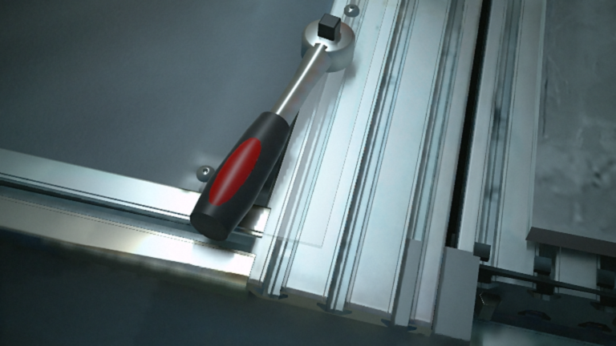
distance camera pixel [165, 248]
Roughly 369 mm
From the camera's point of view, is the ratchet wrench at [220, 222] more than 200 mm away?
Yes
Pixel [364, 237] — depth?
Roughly 381 mm
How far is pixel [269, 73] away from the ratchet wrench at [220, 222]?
Roughly 126 mm
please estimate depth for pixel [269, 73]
Roughly 452 mm
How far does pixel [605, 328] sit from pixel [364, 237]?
Roughly 133 mm
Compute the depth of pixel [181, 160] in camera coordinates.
Roughly 411 mm
